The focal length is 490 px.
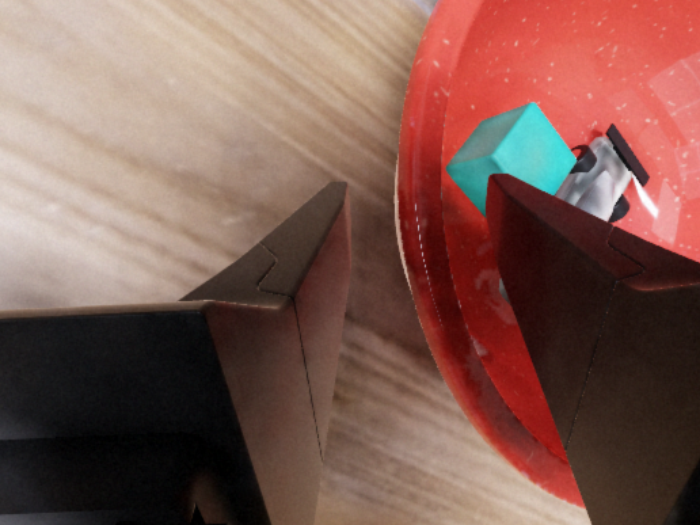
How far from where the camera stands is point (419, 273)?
0.313ft

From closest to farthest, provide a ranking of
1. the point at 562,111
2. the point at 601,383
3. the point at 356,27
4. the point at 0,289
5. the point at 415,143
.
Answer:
1. the point at 601,383
2. the point at 415,143
3. the point at 0,289
4. the point at 356,27
5. the point at 562,111

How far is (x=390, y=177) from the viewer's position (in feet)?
0.505

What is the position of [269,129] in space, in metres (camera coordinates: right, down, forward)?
(-0.023, -0.038, 0.138)

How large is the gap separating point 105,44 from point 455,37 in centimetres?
8.6

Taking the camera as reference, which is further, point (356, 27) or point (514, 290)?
point (356, 27)

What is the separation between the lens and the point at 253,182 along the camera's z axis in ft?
0.447

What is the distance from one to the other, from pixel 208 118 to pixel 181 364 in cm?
10.3

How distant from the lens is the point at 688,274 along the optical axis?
0.061m

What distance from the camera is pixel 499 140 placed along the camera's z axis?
0.139m

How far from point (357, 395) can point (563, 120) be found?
0.415ft

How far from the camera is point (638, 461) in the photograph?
0.062m

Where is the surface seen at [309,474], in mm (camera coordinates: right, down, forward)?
(-6, 32, 77)

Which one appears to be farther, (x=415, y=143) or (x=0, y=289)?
(x=0, y=289)

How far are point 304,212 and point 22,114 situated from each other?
0.246 ft

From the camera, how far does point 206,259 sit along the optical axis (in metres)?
0.132

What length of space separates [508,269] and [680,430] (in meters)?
0.048

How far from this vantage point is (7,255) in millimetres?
114

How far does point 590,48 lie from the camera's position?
0.167 metres

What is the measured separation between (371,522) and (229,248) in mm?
93

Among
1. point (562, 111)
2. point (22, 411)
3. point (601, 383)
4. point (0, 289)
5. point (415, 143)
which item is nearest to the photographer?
point (22, 411)

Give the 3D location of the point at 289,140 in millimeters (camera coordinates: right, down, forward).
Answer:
(-17, -36, 140)

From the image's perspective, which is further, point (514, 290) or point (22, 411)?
point (514, 290)
